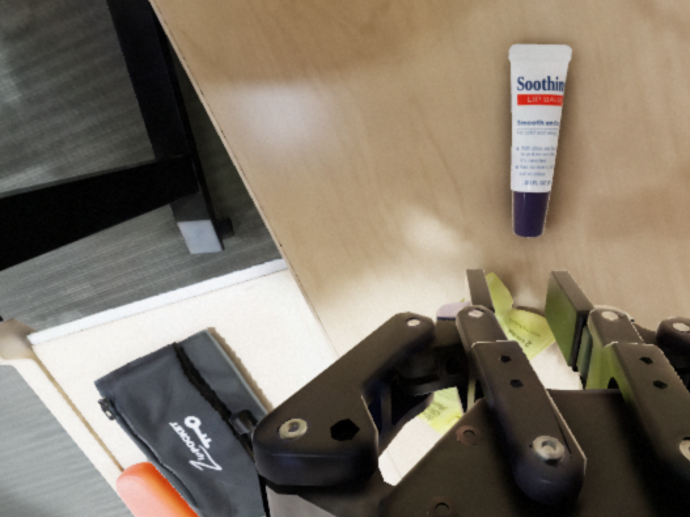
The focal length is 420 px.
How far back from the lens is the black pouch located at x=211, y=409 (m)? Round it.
0.36 metres
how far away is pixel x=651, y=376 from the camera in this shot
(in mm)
75 millimetres
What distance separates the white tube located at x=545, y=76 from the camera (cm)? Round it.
17 centimetres
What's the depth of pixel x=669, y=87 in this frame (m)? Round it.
0.16 metres
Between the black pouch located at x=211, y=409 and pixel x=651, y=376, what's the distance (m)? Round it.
0.34 metres
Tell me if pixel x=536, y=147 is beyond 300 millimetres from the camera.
no
